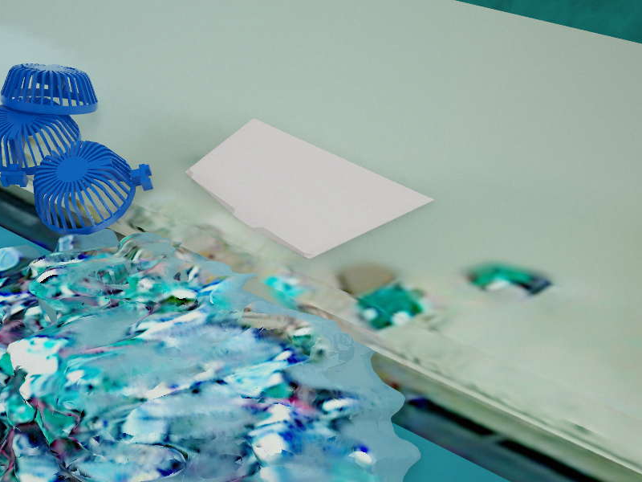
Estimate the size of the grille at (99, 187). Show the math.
Physical size ~ 9.4 cm
Opposite edges: (33, 187), (153, 187)
Apparent size = 153 - 33 = 120 px
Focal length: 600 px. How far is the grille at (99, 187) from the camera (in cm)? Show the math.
Depth = focal length * physical size / apparent size = 600 * 9.4 / 120 = 47.0 cm
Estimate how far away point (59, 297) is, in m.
0.39
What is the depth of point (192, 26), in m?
0.69
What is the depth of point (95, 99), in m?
0.56
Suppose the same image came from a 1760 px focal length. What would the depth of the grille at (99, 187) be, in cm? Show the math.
Depth = focal length * physical size / apparent size = 1760 * 9.4 / 120 = 137.9 cm
